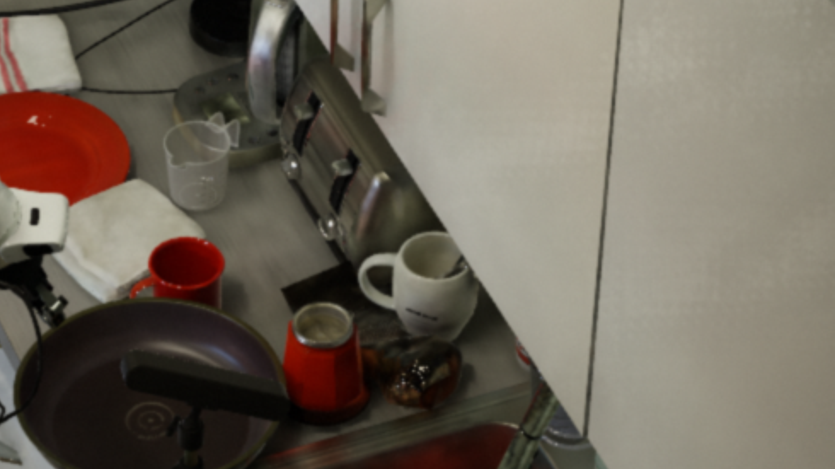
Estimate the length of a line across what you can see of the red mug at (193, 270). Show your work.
Actual span ≈ 8.8 cm
Edges: (148, 265), (221, 274)
Apparent span = √((221 − 148)² + (274 − 265)²) = 74 px
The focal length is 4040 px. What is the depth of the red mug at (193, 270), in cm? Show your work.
Distance = focal length × actual span ÷ apparent span = 4040 × 8.8 ÷ 74 = 480.4 cm
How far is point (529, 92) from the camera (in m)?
3.88
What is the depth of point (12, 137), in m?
5.07
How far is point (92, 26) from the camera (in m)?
5.25
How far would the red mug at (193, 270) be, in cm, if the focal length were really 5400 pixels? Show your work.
Distance = focal length × actual span ÷ apparent span = 5400 × 8.8 ÷ 74 = 642.2 cm
